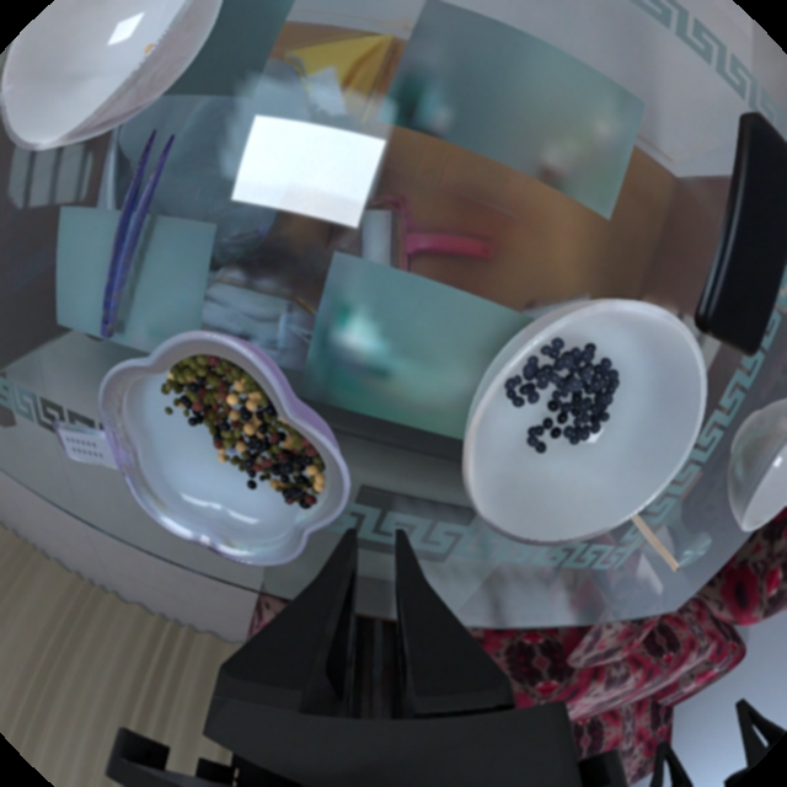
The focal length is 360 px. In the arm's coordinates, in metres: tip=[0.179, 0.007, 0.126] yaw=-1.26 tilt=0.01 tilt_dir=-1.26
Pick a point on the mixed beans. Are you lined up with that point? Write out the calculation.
Mixed beans: pixel (196, 385)
Where the gripper would land: (380, 432)
Error right in the image: about -0.087 m
Error up in the image: about 0.040 m
Image right, in the arm's axes = (cos(yaw), sin(yaw)) = (cos(-1.26), sin(-1.26)) = (0.306, -0.952)
Image up, in the arm's axes = (-sin(yaw), cos(yaw)) = (0.952, 0.306)
Move = error right * image right + error up * image up = -0.087 * (0.306, -0.952) + 0.040 * (0.952, 0.306) = (0.011, 0.095) m
Goal = tip + move = (0.179, 0.007) + (0.011, 0.095) = (0.190, 0.102) m
Distance to move = sqrt(0.011^2 + 0.095^2) = 0.096 m
Lined up (within 0.02 m)? 0.096 >= 0.02, so no
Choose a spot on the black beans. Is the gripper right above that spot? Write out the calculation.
Black beans: pixel (563, 360)
Where the gripper would land: (380, 432)
Error right in the image: about 0.085 m
Error up in the image: about 0.051 m
Image right, in the arm's axes = (cos(yaw), sin(yaw)) = (cos(-1.26), sin(-1.26)) = (0.306, -0.952)
Image up, in the arm's axes = (-sin(yaw), cos(yaw)) = (0.952, 0.306)
Move = error right * image right + error up * image up = 0.085 * (0.306, -0.952) + 0.051 * (0.952, 0.306) = (0.075, -0.065) m
Goal = tip + move = (0.179, 0.007) + (0.075, -0.065) = (0.254, -0.058) m
Distance to move = sqrt(0.075^2 + (-0.065)^2) = 0.099 m
Lined up (within 0.02 m)? 0.099 >= 0.02, so no
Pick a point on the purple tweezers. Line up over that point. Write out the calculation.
Purple tweezers: pixel (113, 303)
Where the gripper would land: (380, 432)
Error right in the image: about -0.143 m
Error up in the image: about 0.083 m
Image right, in the arm's axes = (cos(yaw), sin(yaw)) = (cos(-1.26), sin(-1.26)) = (0.306, -0.952)
Image up, in the arm's axes = (-sin(yaw), cos(yaw)) = (0.952, 0.306)
Move = error right * image right + error up * image up = -0.143 * (0.306, -0.952) + 0.083 * (0.952, 0.306) = (0.035, 0.162) m
Goal = tip + move = (0.179, 0.007) + (0.035, 0.162) = (0.214, 0.169) m
Distance to move = sqrt(0.035^2 + 0.162^2) = 0.166 m
Lined up before the move (within 0.02 m)? 0.166 >= 0.02, so no
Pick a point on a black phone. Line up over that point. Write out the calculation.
Black phone: pixel (743, 314)
Where the gripper would land: (380, 432)
Error right in the image: about 0.224 m
Error up in the image: about 0.085 m
Image right, in the arm's axes = (cos(yaw), sin(yaw)) = (cos(-1.26), sin(-1.26)) = (0.306, -0.952)
Image up, in the arm's axes = (-sin(yaw), cos(yaw)) = (0.952, 0.306)
Move = error right * image right + error up * image up = 0.224 * (0.306, -0.952) + 0.085 * (0.952, 0.306) = (0.149, -0.187) m
Goal = tip + move = (0.179, 0.007) + (0.149, -0.187) = (0.328, -0.180) m
Distance to move = sqrt(0.149^2 + (-0.187)^2) = 0.239 m
Lined up before the move (within 0.02 m)? 0.239 >= 0.02, so no
